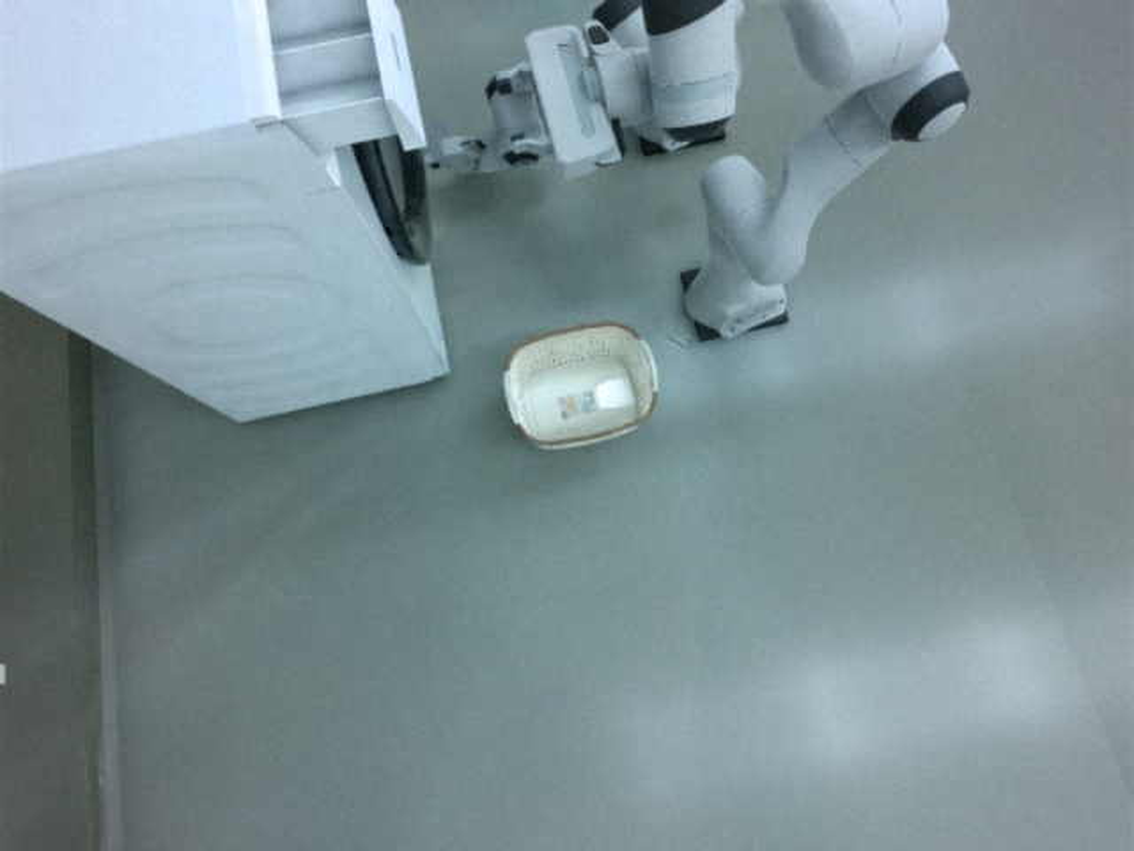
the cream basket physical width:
0.30 metres
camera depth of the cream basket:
1.52 metres
